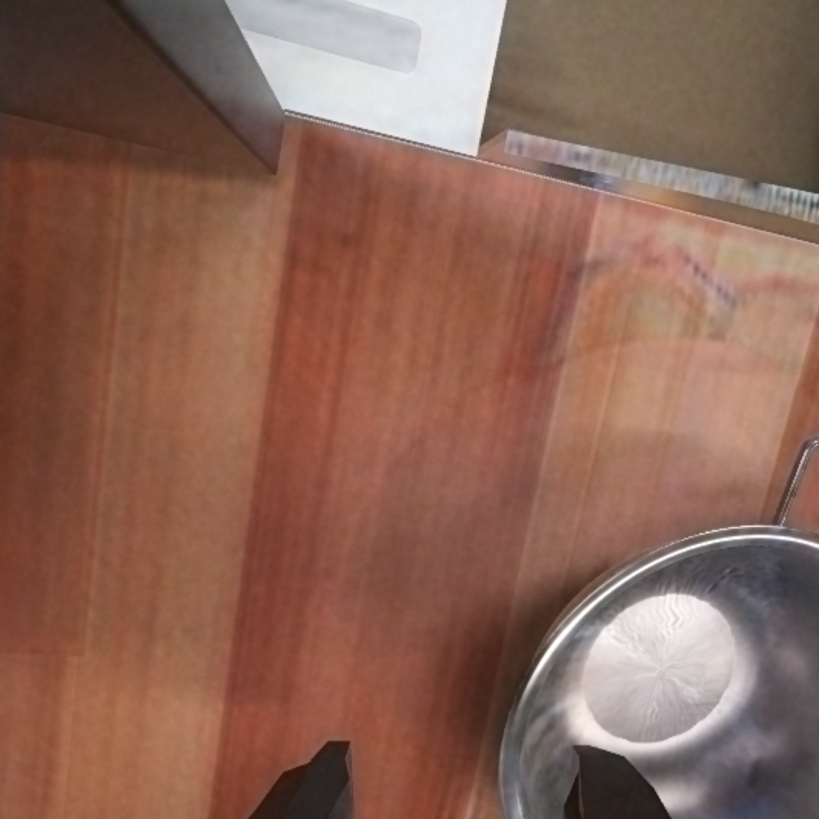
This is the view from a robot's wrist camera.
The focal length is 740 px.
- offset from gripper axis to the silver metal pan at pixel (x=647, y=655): right: 4.3 centimeters, then up: 0.1 centimeters
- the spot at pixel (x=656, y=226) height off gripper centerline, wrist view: up: 10.2 centimeters
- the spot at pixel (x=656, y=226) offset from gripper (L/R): right: 4.0 centimeters
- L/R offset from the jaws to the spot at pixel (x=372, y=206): left: 1.8 centimeters
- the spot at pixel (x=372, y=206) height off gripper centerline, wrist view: up: 10.5 centimeters
